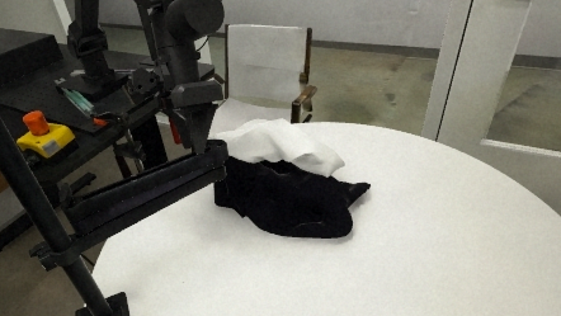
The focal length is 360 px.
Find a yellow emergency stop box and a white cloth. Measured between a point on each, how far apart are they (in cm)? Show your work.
Yellow emergency stop box: pixel (55, 138), depth ~ 73.1 cm
White cloth: pixel (287, 136), depth ~ 74.5 cm
Gap across the image ~ 47.9 cm
Depth gap = 74.5 - 73.1 = 1.4 cm
Straight-line distance = sqrt(gap across the image**2 + depth gap**2) = sqrt(47.9**2 + 1.4**2) = 47.9 cm
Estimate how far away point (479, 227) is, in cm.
67.3
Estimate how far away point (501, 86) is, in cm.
135.4
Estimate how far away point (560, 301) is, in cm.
54.6
